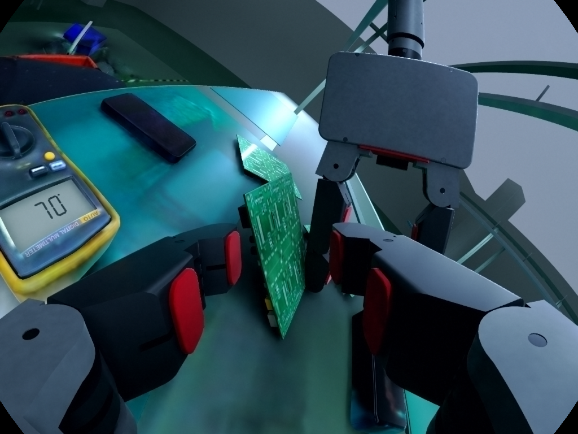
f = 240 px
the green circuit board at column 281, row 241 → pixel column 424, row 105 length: 21 cm.
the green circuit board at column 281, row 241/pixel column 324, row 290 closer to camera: The green circuit board at column 281, row 241.
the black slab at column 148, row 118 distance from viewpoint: 27 cm.
